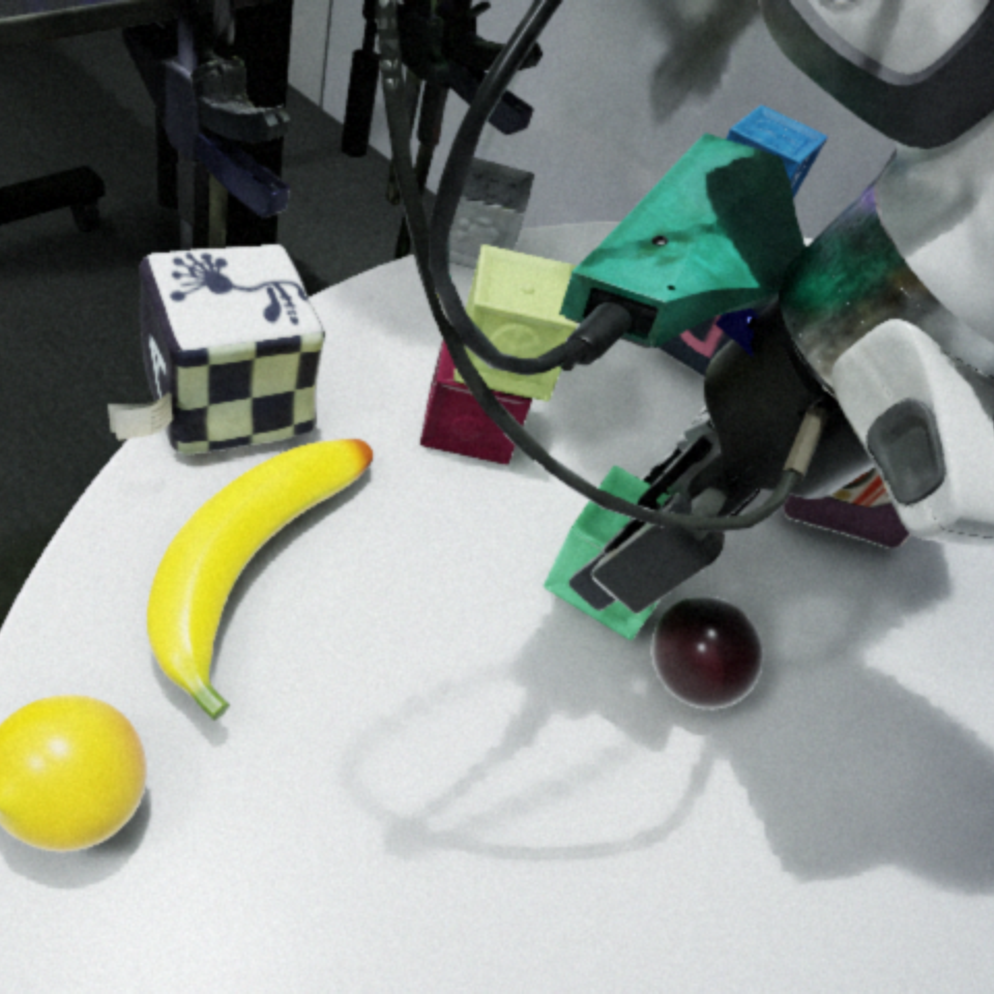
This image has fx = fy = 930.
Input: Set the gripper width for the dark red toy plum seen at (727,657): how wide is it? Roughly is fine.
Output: Roughly 2 inches
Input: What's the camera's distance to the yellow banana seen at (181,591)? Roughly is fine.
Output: Roughly 16 inches
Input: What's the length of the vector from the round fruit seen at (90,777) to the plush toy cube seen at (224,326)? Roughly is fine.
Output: Roughly 9 inches
